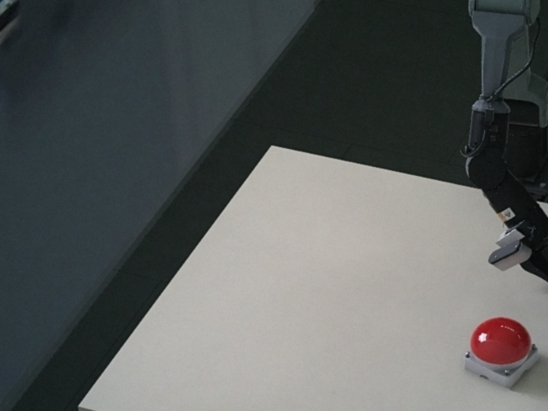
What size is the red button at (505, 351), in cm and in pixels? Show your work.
Physical size ≈ 10.5 cm
Endpoints: (471, 335), (533, 364)
Size in the image = √((533 - 471)² + (364 - 335)²) = 68 px
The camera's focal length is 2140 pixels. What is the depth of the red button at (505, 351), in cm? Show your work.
Depth = focal length × physical size / size in the image = 2140 × 10.5 / 68 = 330.4 cm
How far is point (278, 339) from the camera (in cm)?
326.2
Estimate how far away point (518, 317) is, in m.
3.273
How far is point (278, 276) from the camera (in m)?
3.382
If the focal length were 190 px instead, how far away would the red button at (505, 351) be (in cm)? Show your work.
Depth = focal length × physical size / size in the image = 190 × 10.5 / 68 = 29.3 cm
